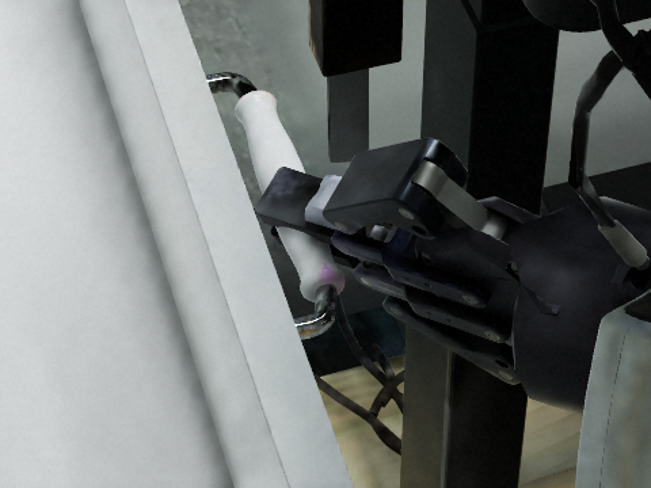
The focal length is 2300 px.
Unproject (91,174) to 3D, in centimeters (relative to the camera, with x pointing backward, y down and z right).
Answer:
(-95.0, -2.9, -9.6)

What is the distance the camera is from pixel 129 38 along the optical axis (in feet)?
2.84

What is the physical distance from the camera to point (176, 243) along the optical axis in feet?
2.82

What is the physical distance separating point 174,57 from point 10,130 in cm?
15.2

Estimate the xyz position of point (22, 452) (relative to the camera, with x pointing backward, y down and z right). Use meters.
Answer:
(-0.858, 0.077, -0.113)

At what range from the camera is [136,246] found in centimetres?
92.4

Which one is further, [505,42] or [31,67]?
[505,42]

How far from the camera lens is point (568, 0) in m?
0.79

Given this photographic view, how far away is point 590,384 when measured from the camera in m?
0.70

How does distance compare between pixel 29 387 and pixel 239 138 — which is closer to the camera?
pixel 29 387

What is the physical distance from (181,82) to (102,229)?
12.0 cm

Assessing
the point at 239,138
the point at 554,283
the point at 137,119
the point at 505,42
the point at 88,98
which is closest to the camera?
the point at 554,283

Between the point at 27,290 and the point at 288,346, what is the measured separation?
0.19 meters

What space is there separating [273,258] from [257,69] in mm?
219

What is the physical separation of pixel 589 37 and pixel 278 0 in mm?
283

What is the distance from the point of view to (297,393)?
0.74 meters

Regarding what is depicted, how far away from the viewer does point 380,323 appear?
1797 mm

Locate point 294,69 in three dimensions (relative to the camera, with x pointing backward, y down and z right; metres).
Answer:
(-2.036, -0.154, -0.027)

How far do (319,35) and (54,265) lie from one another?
172 mm

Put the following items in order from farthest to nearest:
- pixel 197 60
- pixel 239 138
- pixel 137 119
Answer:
1. pixel 239 138
2. pixel 137 119
3. pixel 197 60

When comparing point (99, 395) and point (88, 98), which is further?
point (88, 98)

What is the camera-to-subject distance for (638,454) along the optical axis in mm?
695

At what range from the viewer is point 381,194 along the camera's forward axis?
2.543ft
